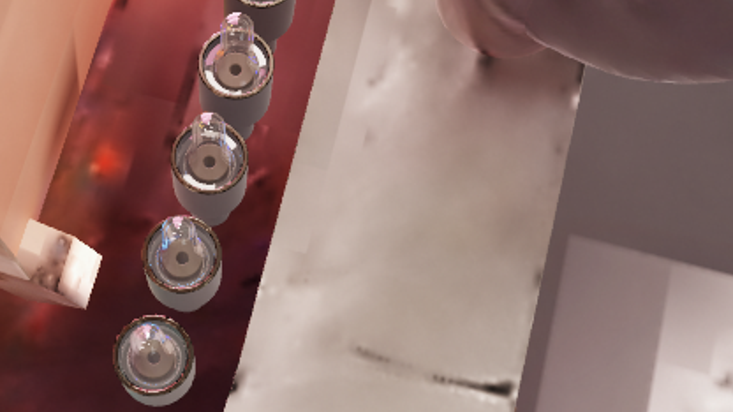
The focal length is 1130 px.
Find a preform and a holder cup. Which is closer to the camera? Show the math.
Preform: pixel (210, 141), depth ≈ 52.1 cm
Holder cup: pixel (231, 108), depth ≈ 58.3 cm
Depths: 52.1 < 58.3
Closer to the camera: preform
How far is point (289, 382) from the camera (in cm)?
59.7
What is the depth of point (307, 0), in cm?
70.0
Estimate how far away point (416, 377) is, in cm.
59.6
